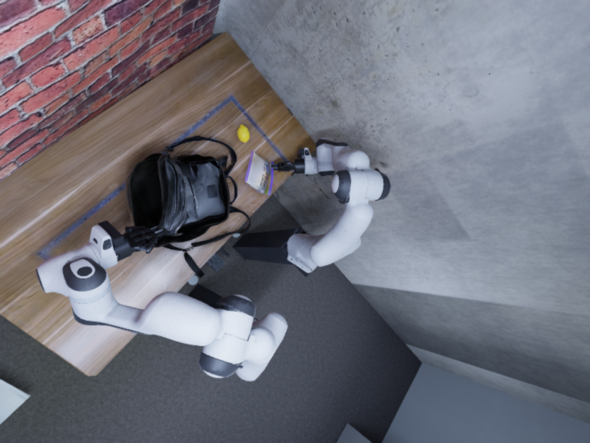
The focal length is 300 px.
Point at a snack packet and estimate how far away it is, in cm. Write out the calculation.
Location: (260, 181)
Edges: (256, 190), (264, 160)
Apparent size = √((264 − 256)² + (190 − 160)²) = 31 px
True size ≈ 15.5 cm
Depth = focal length × true size / apparent size = 300 × 15.5 / 31 = 150.0 cm
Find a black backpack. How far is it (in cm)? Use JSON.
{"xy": [151, 188], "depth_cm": 114.4}
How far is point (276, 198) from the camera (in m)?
2.535
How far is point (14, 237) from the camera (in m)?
1.083
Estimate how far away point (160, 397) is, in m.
2.037
